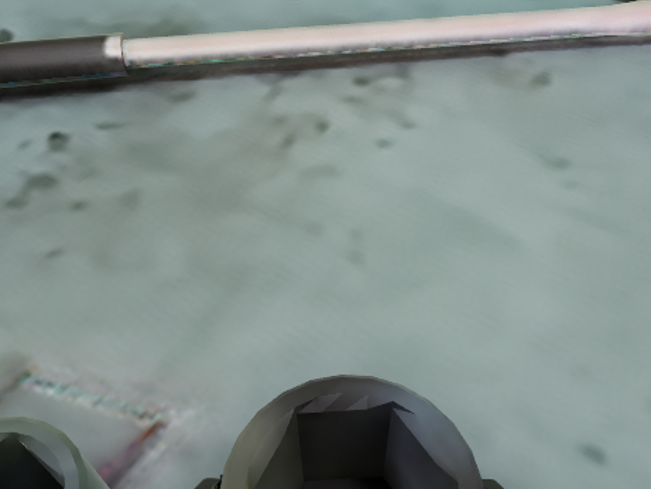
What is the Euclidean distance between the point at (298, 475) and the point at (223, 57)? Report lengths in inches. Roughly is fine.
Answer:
5 inches
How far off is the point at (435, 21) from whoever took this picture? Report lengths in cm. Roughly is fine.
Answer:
19 centimeters
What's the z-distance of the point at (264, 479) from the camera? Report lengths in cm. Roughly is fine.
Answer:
8 centimeters
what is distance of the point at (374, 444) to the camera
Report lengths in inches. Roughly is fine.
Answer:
3 inches
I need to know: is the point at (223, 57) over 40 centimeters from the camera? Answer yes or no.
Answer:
no
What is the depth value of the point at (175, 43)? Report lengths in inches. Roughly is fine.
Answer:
8 inches
